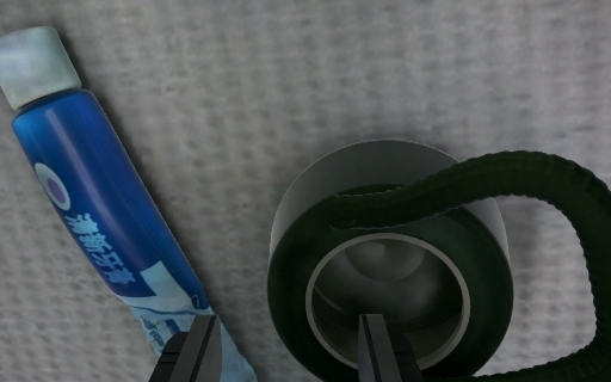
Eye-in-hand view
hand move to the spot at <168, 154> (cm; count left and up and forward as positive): +5.7, +3.9, +8.9
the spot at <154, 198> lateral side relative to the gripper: left
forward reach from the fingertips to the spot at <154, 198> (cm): 9.0
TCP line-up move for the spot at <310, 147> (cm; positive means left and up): -0.7, +4.5
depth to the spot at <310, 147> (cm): 21.5
